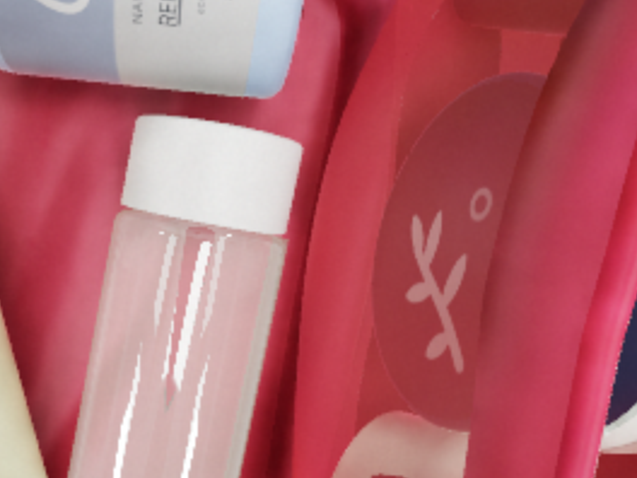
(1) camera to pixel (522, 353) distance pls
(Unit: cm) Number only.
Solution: 7.1
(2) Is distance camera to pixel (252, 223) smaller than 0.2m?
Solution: Yes
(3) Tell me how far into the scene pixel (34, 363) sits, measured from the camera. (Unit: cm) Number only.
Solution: 15.1
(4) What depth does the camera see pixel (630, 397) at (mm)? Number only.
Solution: 95
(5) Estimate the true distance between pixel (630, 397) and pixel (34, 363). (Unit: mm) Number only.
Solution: 122
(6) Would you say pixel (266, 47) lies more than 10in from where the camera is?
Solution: No
